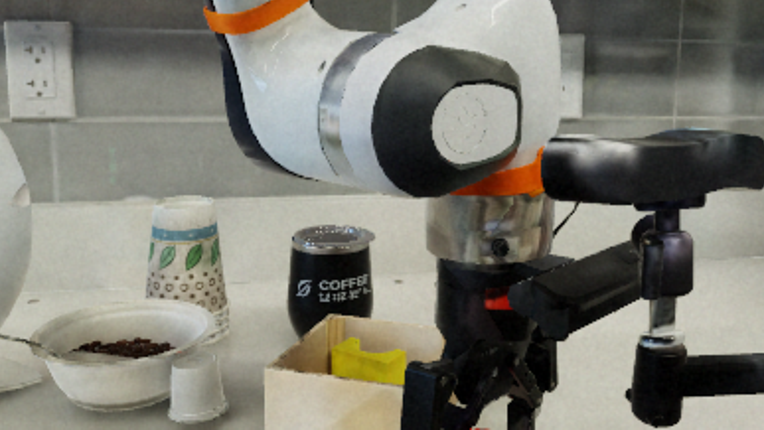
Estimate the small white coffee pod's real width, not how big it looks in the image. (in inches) ~1.6 inches
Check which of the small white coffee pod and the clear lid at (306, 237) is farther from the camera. the clear lid
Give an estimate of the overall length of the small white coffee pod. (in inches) ~2.3 inches
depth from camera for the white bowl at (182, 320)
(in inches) ~33.5 inches
